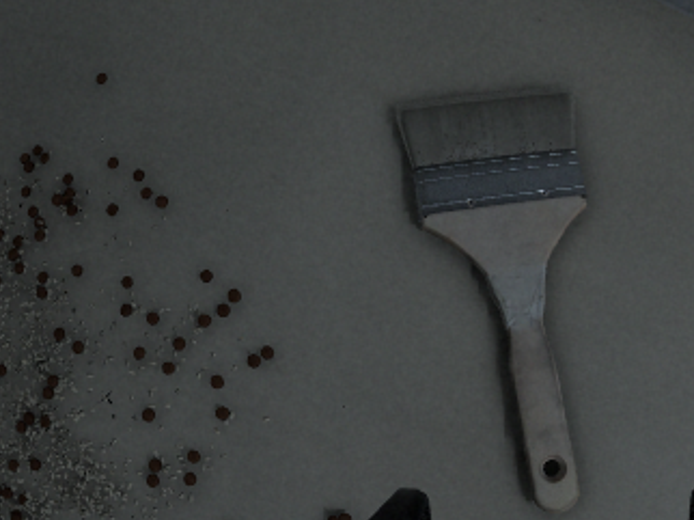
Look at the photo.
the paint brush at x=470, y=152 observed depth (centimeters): 35.7
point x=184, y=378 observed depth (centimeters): 35.6
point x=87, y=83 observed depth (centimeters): 42.3
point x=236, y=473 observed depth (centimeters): 33.8
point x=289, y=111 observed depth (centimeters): 39.2
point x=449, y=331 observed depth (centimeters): 34.2
